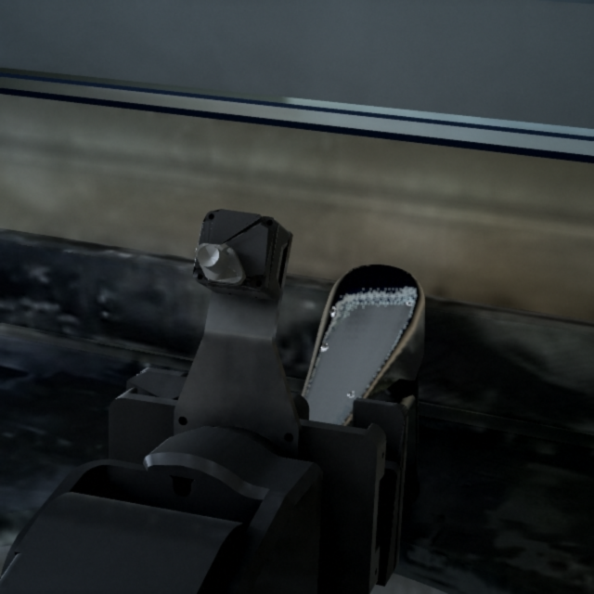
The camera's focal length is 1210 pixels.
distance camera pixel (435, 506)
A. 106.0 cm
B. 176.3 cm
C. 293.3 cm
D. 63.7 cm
D.
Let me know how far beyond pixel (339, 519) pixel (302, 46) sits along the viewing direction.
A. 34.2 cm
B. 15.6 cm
B.
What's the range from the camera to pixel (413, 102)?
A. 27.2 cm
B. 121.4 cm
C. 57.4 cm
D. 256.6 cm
C.
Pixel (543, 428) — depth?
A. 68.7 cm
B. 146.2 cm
A.
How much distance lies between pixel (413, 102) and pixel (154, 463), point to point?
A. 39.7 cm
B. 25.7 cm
B.
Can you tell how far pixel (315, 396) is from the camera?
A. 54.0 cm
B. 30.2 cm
A.
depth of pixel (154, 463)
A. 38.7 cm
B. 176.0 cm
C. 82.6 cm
A.
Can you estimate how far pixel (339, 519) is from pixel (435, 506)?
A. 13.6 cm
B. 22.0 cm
B.
